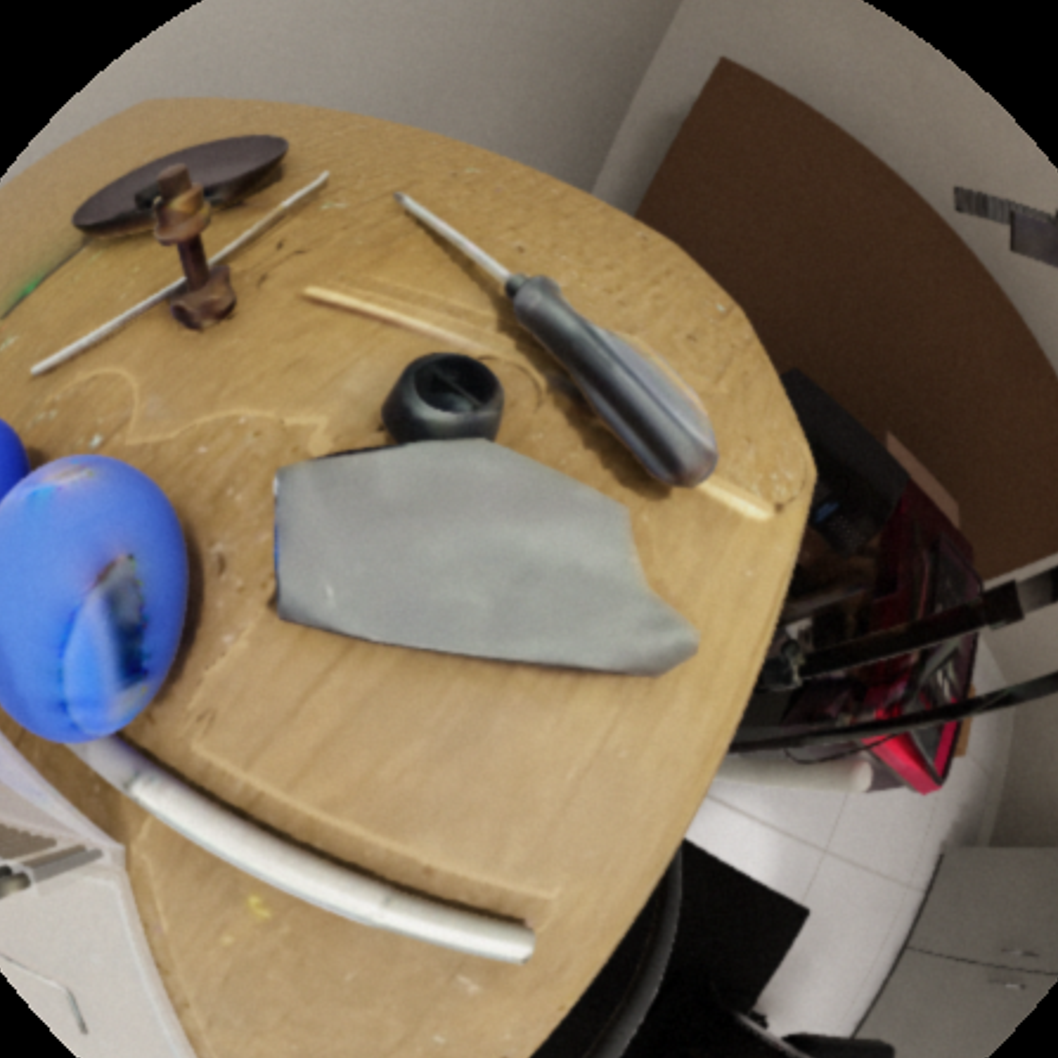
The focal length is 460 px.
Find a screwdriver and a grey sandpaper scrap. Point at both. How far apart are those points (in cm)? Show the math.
Screwdriver: pixel (666, 408), depth ≈ 8.4 cm
Grey sandpaper scrap: pixel (448, 559), depth ≈ 7.9 cm
Gap across the image ≈ 5.1 cm
Depth gap = 8.4 − 7.9 = 0.5 cm
Straight-line distance = √(gap across the image² + depth gap²) = √(5.1² + 0.5²) = 5.1 cm
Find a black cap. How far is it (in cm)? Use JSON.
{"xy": [450, 379], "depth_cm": 9.0}
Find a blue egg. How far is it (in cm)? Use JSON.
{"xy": [36, 616], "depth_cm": 3.4}
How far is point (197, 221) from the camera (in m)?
0.060
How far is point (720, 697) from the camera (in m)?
0.093
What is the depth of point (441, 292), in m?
0.108
